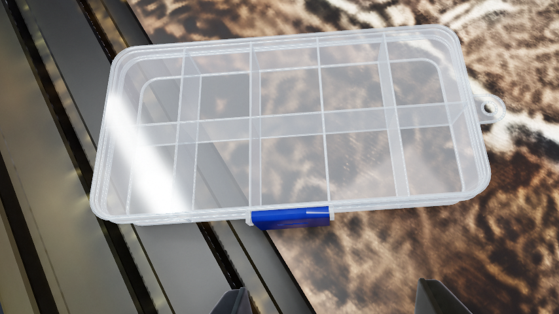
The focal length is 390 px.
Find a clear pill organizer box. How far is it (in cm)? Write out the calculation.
Pixel: (299, 123)
Opposite edges: (98, 145), (505, 115)
Size in pixels = sqrt((505 - 98)**2 + (145 - 115)**2) = 408 px
True size ~ 14.0 cm
Depth = focal length * true size / size in pixels = 390 * 14.0 / 408 = 13.4 cm
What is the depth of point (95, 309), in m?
0.132
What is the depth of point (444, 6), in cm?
17.4
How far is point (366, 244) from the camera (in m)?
0.137
